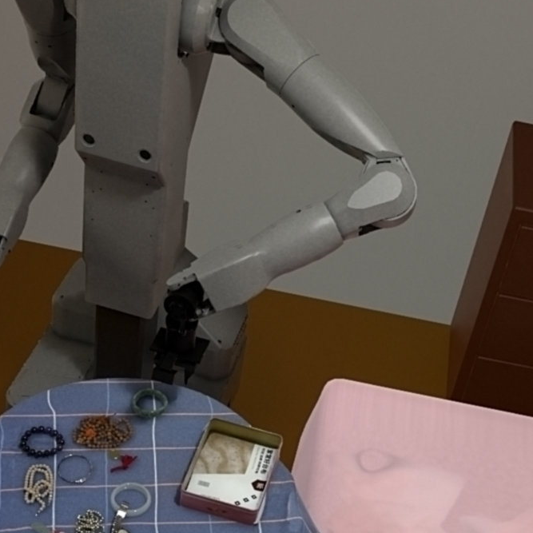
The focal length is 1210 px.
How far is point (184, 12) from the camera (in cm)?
229.4
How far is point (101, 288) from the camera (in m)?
2.786
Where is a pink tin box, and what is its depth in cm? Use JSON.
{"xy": [275, 442], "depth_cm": 240.9}
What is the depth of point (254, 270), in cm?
224.7
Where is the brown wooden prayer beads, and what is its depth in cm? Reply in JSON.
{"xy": [102, 418], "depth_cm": 238.0}
